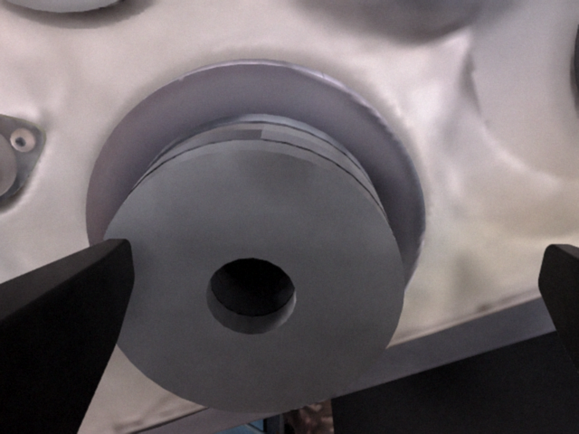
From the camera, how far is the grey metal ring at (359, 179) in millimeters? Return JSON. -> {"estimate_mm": 125}
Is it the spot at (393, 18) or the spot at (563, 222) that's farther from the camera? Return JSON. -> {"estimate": "spot at (563, 222)"}
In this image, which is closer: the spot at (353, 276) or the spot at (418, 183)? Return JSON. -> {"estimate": "spot at (353, 276)"}
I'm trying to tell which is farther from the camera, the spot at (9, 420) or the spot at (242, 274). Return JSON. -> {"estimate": "spot at (242, 274)"}
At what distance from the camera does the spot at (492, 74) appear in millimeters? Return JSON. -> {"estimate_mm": 146}
